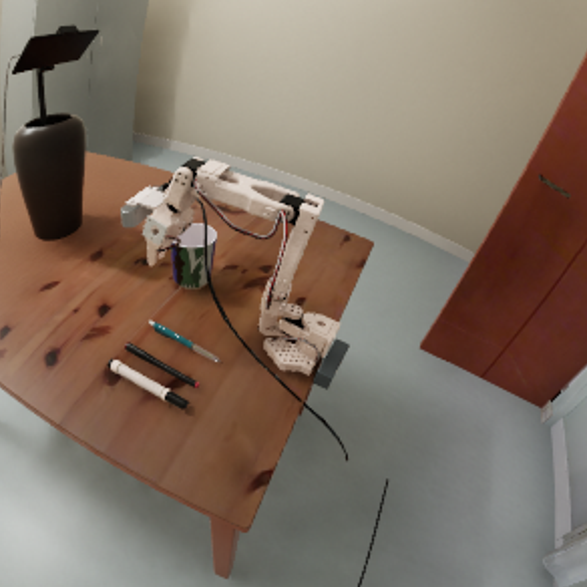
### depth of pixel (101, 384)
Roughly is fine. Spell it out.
forty-nine centimetres

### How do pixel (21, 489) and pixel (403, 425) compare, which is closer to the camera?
pixel (21, 489)

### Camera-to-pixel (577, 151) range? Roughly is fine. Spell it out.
one hundred five centimetres

